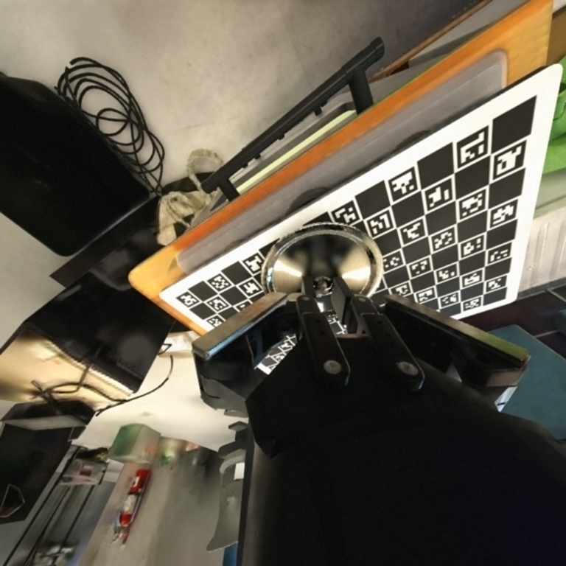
> Checking: how far is pixel (483, 427) from my camera right now in millimetres?
34
> Find which of pixel (531, 412) and pixel (341, 44) lies farther from the camera.
pixel (341, 44)
> Estimate how far from the lens the black case @ (72, 164) is. In millimetres, please.
525
> Could you check which is nearer to the camera, pixel (60, 172) or pixel (382, 385)?
pixel (382, 385)
> Report the depth value at pixel (203, 39). In millimetres, please.
506
> What distance separates pixel (146, 284) from the camera in millimetres?
250
